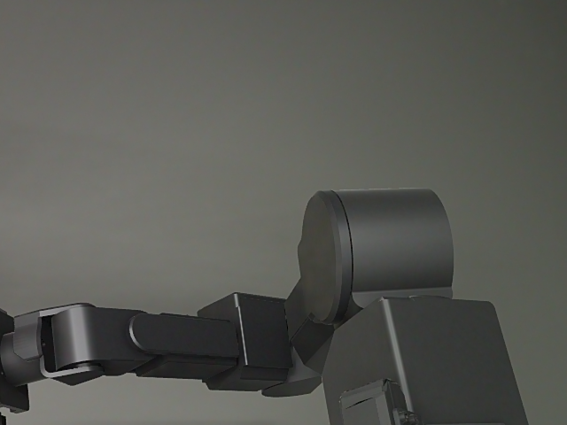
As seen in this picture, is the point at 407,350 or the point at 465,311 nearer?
the point at 407,350

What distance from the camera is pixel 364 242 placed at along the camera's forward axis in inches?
26.63

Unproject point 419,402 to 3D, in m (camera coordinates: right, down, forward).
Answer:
(0.101, 0.141, 0.604)

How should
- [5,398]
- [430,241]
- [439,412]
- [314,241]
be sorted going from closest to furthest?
[439,412]
[430,241]
[314,241]
[5,398]

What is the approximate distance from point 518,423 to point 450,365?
2.75 inches

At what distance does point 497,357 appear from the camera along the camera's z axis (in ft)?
2.167

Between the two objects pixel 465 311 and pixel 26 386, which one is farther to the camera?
pixel 26 386

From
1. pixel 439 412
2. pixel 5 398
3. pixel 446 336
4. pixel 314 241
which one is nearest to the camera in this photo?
pixel 439 412

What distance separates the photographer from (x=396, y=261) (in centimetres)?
68.1

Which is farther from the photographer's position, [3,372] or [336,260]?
[3,372]

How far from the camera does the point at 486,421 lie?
0.623 metres

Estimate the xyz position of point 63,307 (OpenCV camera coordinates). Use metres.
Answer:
(-0.231, 0.100, 0.843)

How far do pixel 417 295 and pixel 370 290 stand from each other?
0.137ft

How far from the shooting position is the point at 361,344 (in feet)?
2.162

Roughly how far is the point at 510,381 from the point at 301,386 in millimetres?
426

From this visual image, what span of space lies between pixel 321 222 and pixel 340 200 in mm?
28

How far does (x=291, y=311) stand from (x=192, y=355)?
12.2cm

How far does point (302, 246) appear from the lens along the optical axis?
777mm

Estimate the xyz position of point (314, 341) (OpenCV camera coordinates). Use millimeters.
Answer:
(33, 136, 853)

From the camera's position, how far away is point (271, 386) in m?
1.015

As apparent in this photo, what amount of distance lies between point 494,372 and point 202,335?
1.215 ft

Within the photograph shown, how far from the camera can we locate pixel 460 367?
2.092ft

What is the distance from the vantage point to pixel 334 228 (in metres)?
0.678
